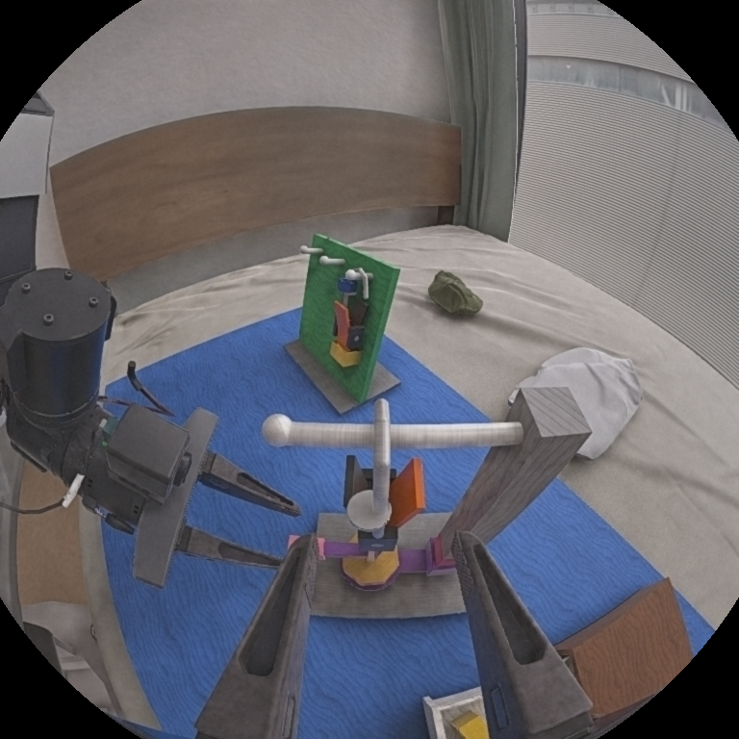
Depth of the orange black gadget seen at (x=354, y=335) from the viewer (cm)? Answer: 33.0
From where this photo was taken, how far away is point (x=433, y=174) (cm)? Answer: 106.5
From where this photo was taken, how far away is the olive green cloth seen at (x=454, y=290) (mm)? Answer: 574
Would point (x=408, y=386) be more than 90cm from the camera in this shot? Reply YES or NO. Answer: NO
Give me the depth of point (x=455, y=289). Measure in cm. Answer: 57.6
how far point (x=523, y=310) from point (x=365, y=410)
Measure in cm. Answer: 46.9
